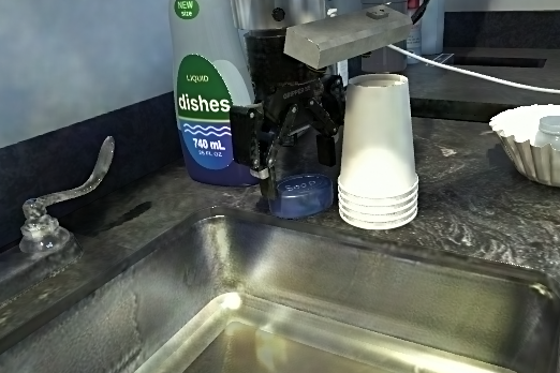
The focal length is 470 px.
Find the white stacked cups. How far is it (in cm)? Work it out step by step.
Pixel: (380, 115)
Edge pixels: (378, 74), (378, 198)
Apparent span = 198 - 74 = 124 px
Real span: about 12.9 cm
Distance from the camera = focal length * real span / apparent span = 470 * 12.9 / 124 = 48.9 cm
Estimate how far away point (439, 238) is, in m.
0.467
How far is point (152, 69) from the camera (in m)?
0.660
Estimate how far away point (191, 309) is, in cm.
56.9
